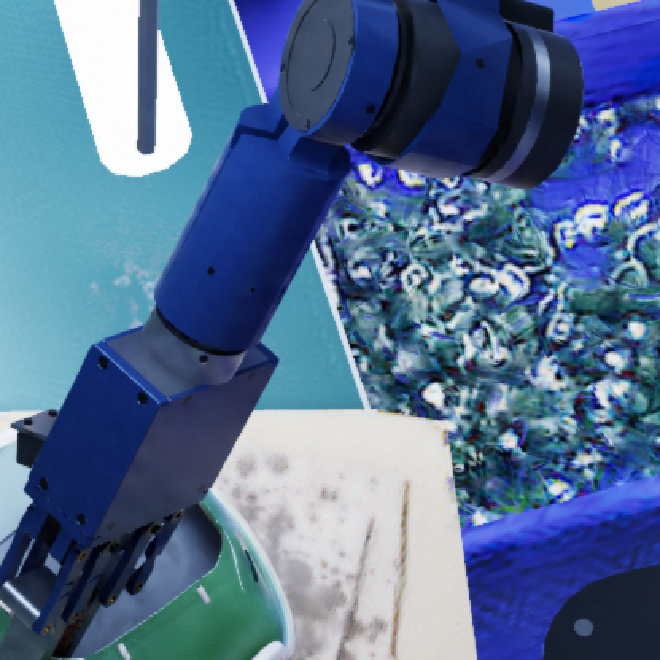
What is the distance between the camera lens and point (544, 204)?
205.2 centimetres

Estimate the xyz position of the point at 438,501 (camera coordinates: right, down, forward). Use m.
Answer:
(0.054, 0.086, 1.357)

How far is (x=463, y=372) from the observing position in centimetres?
196.6

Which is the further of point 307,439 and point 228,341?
point 307,439

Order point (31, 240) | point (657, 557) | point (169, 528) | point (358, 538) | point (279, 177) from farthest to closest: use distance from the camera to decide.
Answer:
point (657, 557) → point (31, 240) → point (358, 538) → point (169, 528) → point (279, 177)

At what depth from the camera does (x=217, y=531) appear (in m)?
1.256

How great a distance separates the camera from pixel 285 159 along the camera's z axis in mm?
1034

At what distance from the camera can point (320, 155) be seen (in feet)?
3.397

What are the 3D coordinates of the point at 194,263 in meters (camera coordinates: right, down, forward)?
(-0.053, -0.026, 1.061)

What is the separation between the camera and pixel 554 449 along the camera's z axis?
6.374 feet

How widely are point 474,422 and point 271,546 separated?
0.625 m

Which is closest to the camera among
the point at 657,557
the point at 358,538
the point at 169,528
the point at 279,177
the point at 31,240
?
the point at 279,177

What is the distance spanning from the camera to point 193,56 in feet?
4.932

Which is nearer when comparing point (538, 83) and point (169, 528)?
point (538, 83)

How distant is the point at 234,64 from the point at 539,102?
48.9 centimetres

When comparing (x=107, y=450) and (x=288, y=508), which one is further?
(x=288, y=508)

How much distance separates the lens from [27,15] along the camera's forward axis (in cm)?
151.1

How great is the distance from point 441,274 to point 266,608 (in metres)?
0.822

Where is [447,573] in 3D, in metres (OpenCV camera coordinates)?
(0.058, 0.120, 1.335)

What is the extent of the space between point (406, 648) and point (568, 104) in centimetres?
36.7

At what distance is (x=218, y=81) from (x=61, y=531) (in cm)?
44.5

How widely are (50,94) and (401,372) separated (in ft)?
1.772

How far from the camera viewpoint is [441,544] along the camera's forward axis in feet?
4.409
